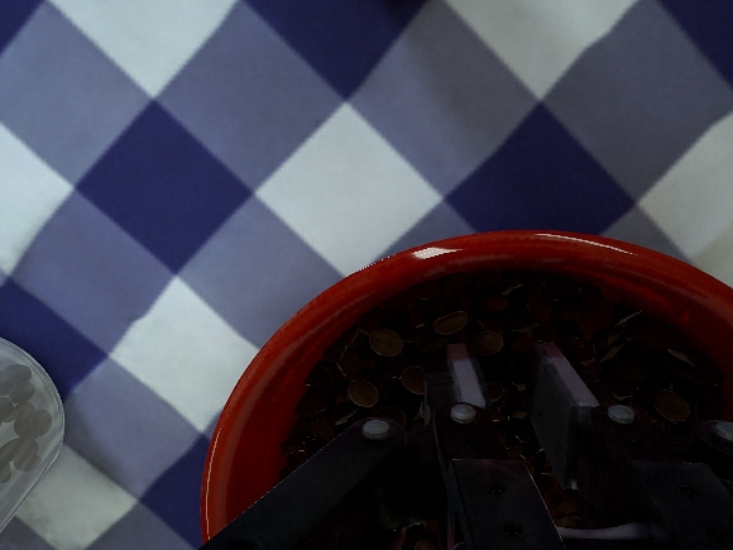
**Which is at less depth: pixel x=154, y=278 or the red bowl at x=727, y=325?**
The red bowl at x=727, y=325.

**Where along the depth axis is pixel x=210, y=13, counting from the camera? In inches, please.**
6.8 inches.

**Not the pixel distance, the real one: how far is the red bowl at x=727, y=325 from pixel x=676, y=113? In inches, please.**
2.9 inches.

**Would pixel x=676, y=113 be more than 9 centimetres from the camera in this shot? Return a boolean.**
True

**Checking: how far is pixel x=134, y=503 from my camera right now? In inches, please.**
8.7 inches.

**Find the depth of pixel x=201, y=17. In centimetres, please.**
17.2 centimetres.

